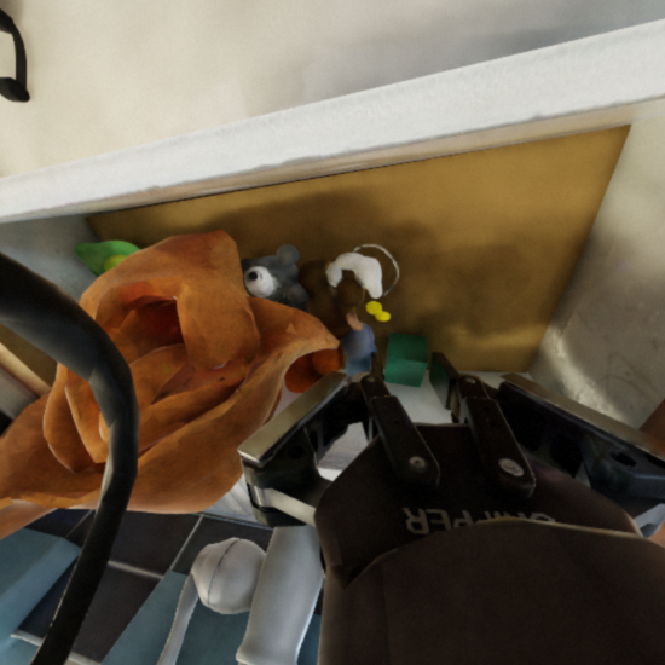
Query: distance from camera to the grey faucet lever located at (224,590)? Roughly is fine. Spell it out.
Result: Thirteen centimetres
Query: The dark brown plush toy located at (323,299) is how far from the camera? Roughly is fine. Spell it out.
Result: Fifteen centimetres
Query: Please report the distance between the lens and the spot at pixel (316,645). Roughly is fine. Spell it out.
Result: Thirteen centimetres
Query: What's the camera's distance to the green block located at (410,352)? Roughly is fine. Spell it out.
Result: Seventeen centimetres
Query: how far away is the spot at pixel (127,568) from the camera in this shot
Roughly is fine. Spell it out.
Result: Twenty-two centimetres
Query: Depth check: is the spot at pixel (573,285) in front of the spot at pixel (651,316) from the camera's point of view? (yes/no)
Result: No
